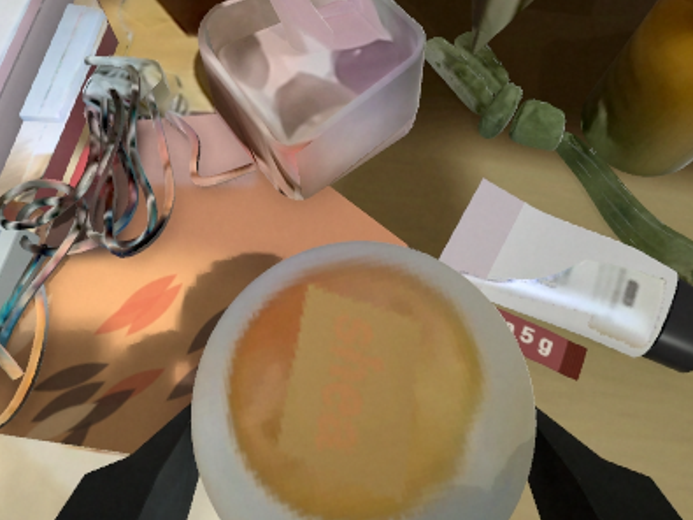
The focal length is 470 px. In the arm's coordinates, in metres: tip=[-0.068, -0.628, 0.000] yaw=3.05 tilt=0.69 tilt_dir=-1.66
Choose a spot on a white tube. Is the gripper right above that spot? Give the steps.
White tube: pixel (523, 241)
Going straight down, the gripper lands at: (358, 391)
Offset right in the image ≈ 0.091 m
Offset up in the image ≈ 0.085 m
Image right, in the arm's axes = (cos(yaw), sin(yaw)) = (cos(3.05), sin(3.05)) = (-0.996, 0.091)
Image up, in the arm's axes = (-sin(yaw), cos(yaw)) = (-0.091, -0.996)
Move = offset right * image right + offset up * image up = 0.091 * (-0.996, 0.091) + 0.085 * (-0.091, -0.996) = (-0.098, -0.076) m
Goal = tip + move = (-0.068, -0.628) + (-0.098, -0.076) = (-0.166, -0.704) m
Length of the move = sqrt((-0.098)^2 + (-0.076)^2) = 0.124 m
Lined up (within 0.02 m)? 0.124 >= 0.02, so no
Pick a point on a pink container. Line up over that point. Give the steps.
Pink container: pixel (339, 74)
Going straight down, the gripper lands at: (358, 391)
Offset right in the image ≈ -0.007 m
Offset up in the image ≈ 0.163 m
Image right, in the arm's axes = (cos(yaw), sin(yaw)) = (cos(3.05), sin(3.05)) = (-0.996, 0.091)
Image up, in the arm's axes = (-sin(yaw), cos(yaw)) = (-0.091, -0.996)
Move = offset right * image right + offset up * image up = -0.007 * (-0.996, 0.091) + 0.163 * (-0.091, -0.996) = (-0.008, -0.163) m
Goal = tip + move = (-0.068, -0.628) + (-0.008, -0.163) = (-0.076, -0.791) m
Length of the move = sqrt((-0.008)^2 + (-0.163)^2) = 0.163 m
Lined up already (within 0.02 m)? 0.163 >= 0.02, so no
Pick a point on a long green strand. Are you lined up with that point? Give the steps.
Long green strand: pixel (625, 211)
Going straight down, the gripper lands at: (358, 391)
Offset right in the image ≈ 0.145 m
Offset up in the image ≈ 0.101 m
Image right, in the arm's axes = (cos(yaw), sin(yaw)) = (cos(3.05), sin(3.05)) = (-0.996, 0.091)
Image up, in the arm's axes = (-sin(yaw), cos(yaw)) = (-0.091, -0.996)
Move = offset right * image right + offset up * image up = 0.145 * (-0.996, 0.091) + 0.101 * (-0.091, -0.996) = (-0.154, -0.087) m
Goal = tip + move = (-0.068, -0.628) + (-0.154, -0.087) = (-0.222, -0.715) m
Length of the move = sqrt((-0.154)^2 + (-0.087)^2) = 0.177 m
Lined up (within 0.02 m)? 0.177 >= 0.02, so no
